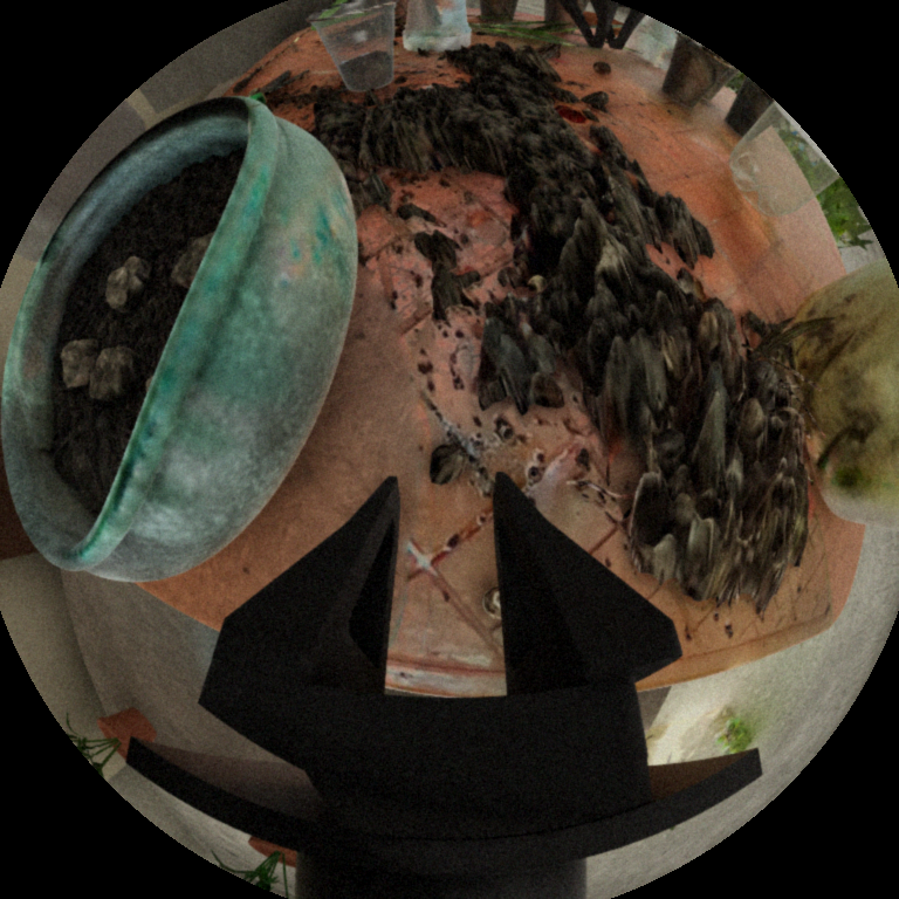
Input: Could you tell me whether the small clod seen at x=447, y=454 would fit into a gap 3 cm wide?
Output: yes
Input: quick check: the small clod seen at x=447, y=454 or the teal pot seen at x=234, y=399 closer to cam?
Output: the teal pot
